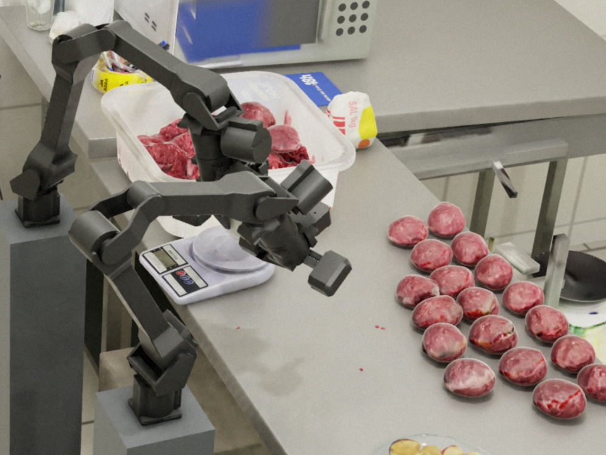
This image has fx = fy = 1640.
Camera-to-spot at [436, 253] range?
2.85 meters

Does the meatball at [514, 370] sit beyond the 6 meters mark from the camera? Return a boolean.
False

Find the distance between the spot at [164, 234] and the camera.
2.89 meters

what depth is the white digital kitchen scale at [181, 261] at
2.78 meters

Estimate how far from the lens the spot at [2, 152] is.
3.73 meters

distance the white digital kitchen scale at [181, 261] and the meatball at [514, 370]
0.60 meters

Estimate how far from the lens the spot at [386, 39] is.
3.65 meters

